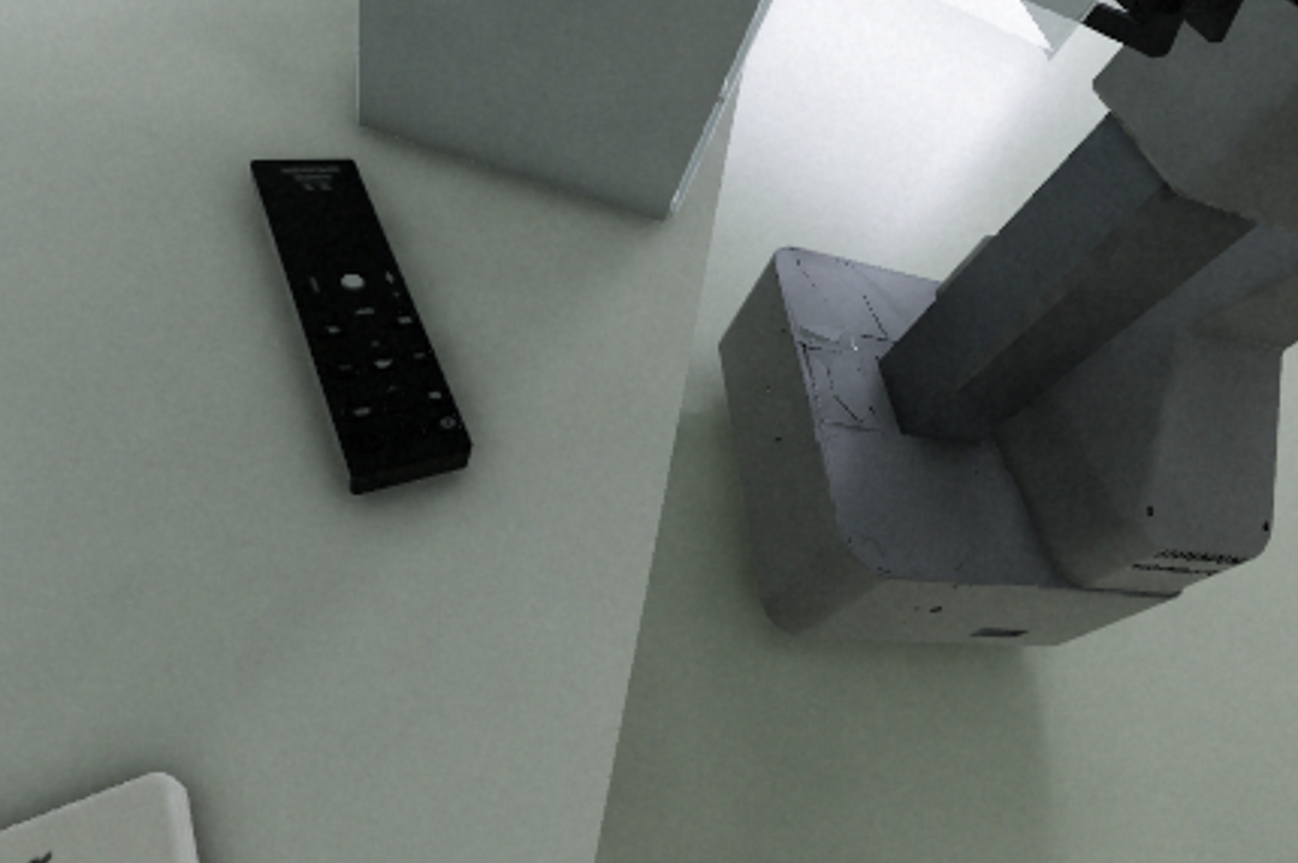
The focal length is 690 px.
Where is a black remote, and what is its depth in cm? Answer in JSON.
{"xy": [369, 381], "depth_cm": 23.7}
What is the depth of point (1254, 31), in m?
0.501
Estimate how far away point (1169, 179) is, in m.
0.546
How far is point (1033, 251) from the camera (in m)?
0.684
